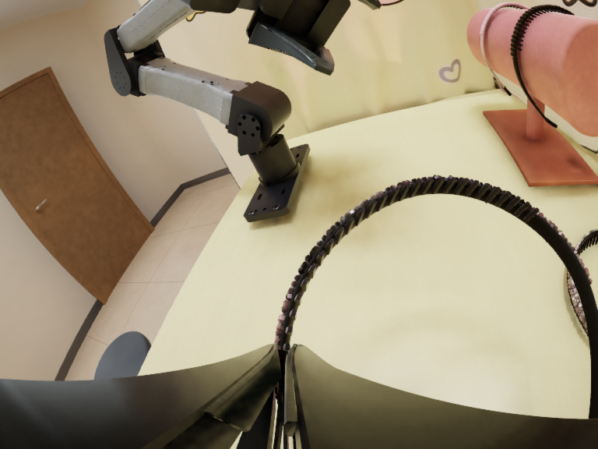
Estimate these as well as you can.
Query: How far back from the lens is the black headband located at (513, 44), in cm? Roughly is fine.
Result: Roughly 16 cm
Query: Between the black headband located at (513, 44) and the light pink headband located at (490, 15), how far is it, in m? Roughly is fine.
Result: Roughly 0.11 m
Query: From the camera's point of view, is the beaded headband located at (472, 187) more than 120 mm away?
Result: Nope
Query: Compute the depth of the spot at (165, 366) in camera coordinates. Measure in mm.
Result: Roughly 236 mm
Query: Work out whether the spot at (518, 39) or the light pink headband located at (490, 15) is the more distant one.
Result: The light pink headband located at (490, 15)
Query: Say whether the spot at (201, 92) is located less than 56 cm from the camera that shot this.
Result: Yep
